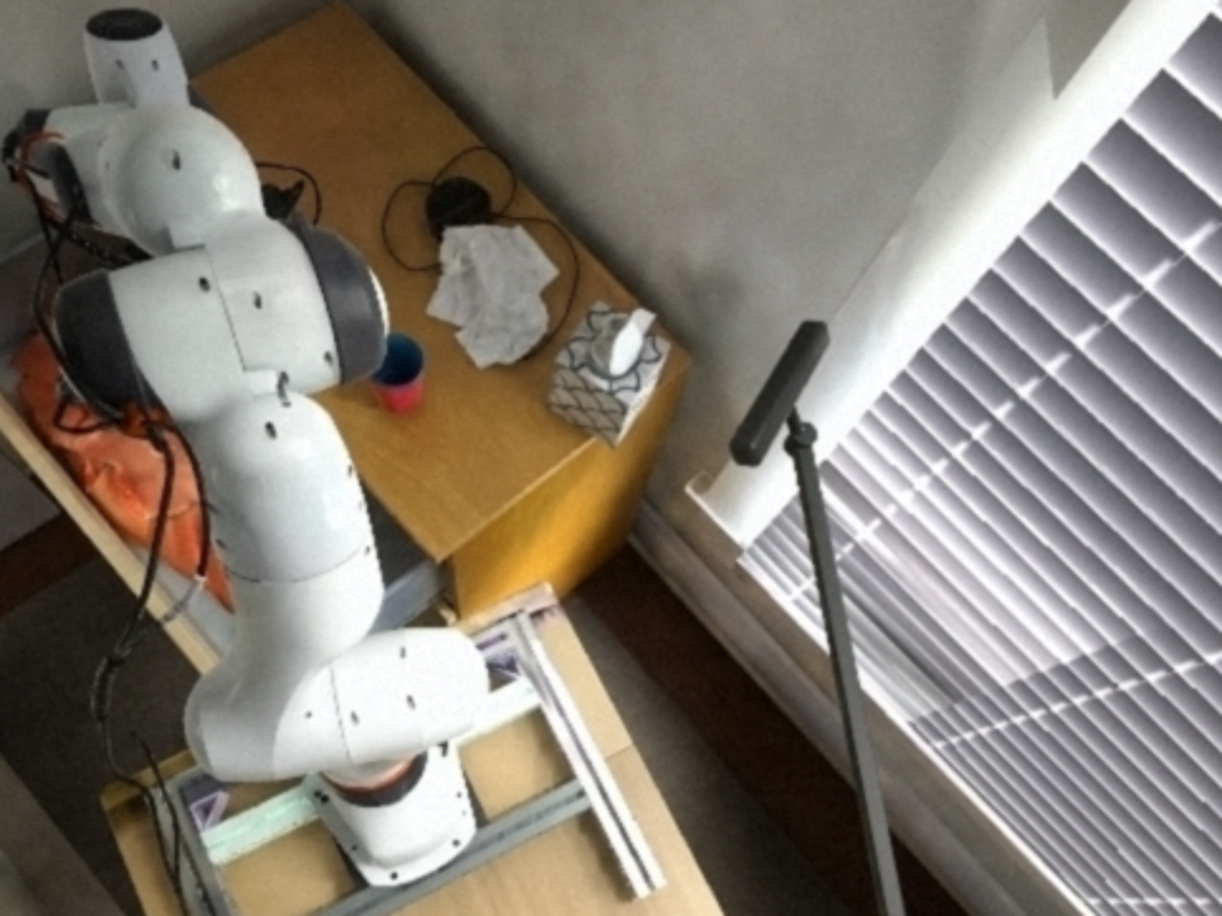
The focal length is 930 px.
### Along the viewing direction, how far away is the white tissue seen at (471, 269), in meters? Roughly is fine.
1.3

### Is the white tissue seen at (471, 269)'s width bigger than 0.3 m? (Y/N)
N

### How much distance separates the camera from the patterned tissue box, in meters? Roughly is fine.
1.2

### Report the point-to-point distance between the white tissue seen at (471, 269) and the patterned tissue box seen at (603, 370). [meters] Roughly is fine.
0.3

